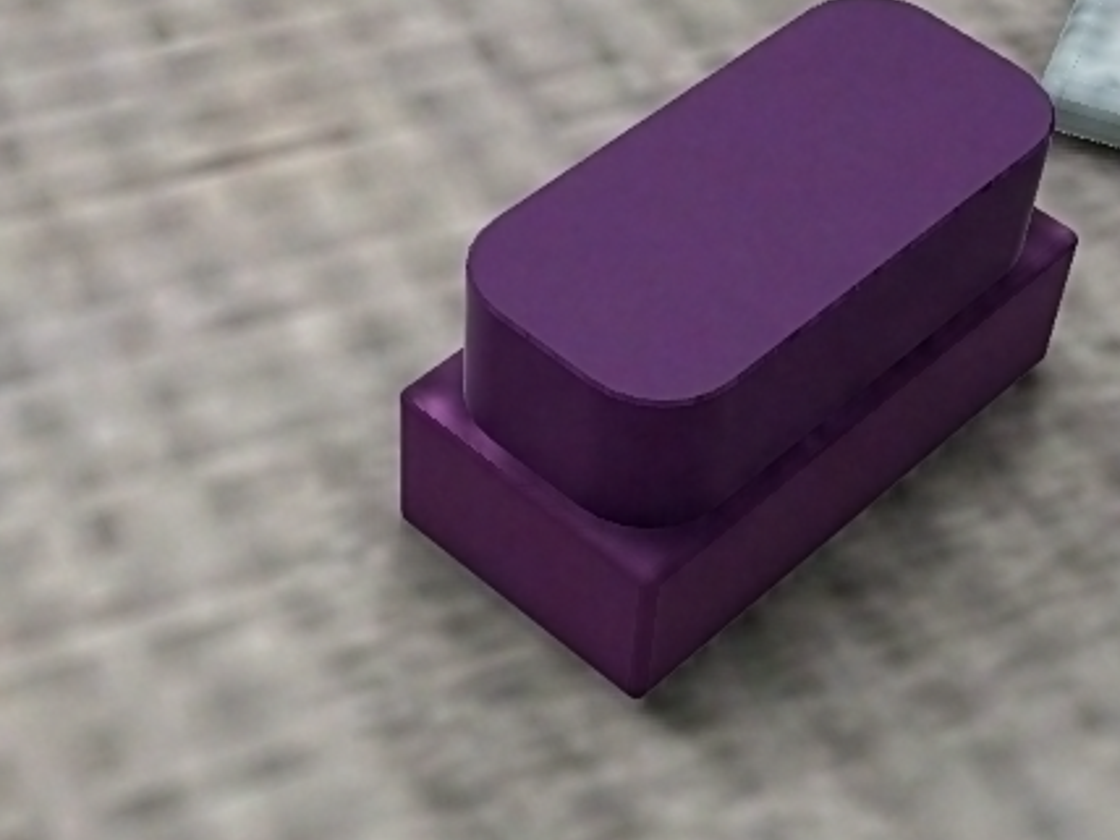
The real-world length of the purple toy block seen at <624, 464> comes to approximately 7.2 centimetres.
